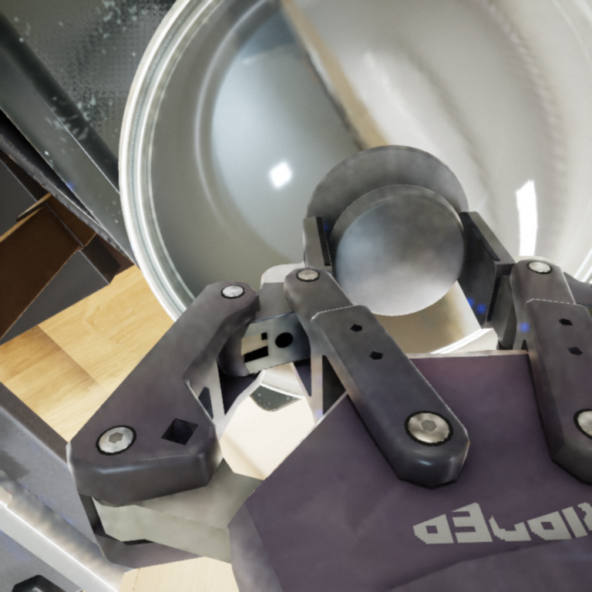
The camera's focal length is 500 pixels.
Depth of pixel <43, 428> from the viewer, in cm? Approx. 49.6 cm.
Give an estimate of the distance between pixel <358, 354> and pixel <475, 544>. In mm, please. Approx. 35 mm.
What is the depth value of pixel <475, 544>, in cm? Approx. 6.5 cm.
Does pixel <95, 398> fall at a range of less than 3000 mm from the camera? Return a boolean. True
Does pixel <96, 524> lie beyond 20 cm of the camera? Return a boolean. False
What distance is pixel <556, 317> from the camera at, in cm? Approx. 9.7 cm.
